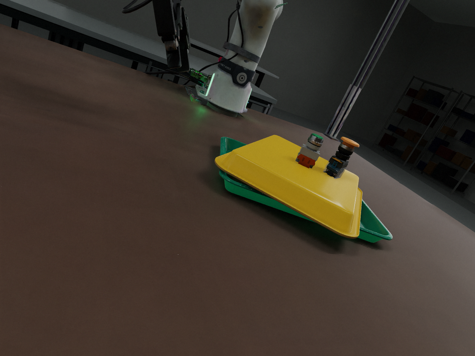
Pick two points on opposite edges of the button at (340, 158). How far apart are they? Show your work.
True span ≈ 8.0 cm
Opposite edges: (330, 176), (351, 139)
Span in the image = √((351 - 330)² + (176 - 139)²) = 43 px
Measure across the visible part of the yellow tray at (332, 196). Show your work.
True span ≈ 26.1 cm
Opposite edges: (241, 146), (361, 212)
Span in the image = √((361 - 241)² + (212 - 146)²) = 137 px
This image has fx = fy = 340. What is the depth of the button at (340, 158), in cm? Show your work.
Depth = focal length × true span / span in the image = 340 × 8.0 / 43 = 63.3 cm
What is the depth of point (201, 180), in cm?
56.6
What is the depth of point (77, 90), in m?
0.73
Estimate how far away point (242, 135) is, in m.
0.95
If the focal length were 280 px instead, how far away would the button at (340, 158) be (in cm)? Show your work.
Depth = focal length × true span / span in the image = 280 × 8.0 / 43 = 52.1 cm
